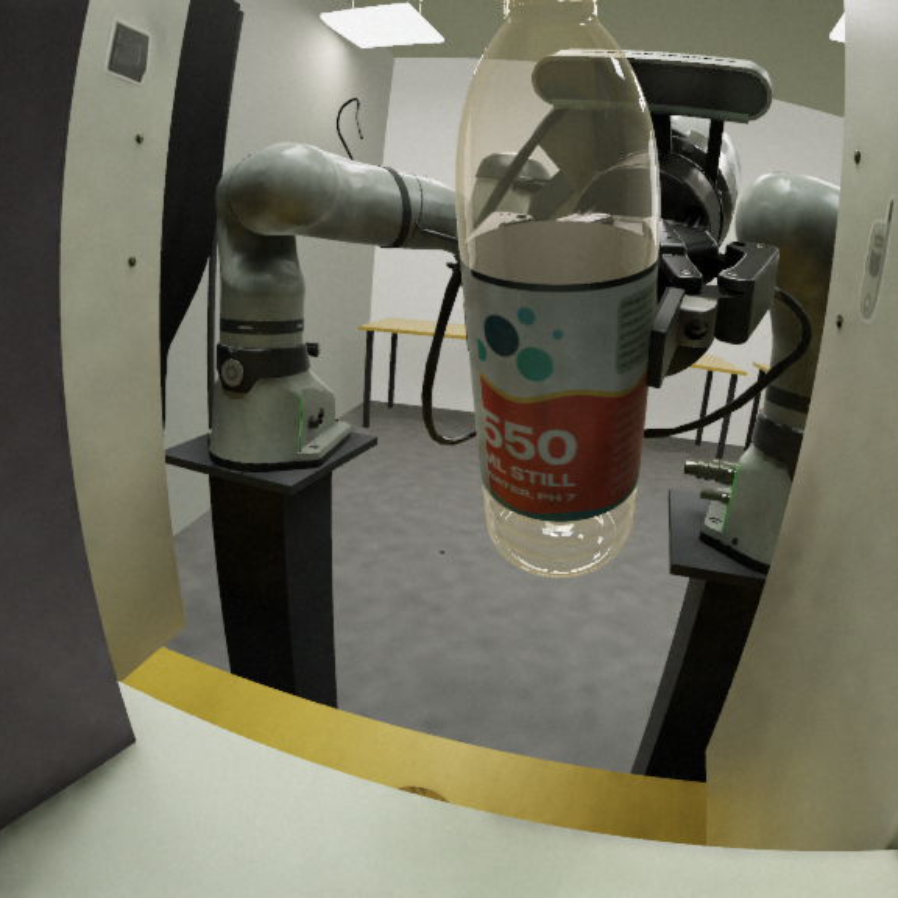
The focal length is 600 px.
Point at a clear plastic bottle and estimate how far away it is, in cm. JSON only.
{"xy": [524, 237], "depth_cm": 15.0}
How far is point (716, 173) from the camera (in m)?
0.29
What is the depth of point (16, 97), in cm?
8.5
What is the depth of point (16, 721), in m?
0.11
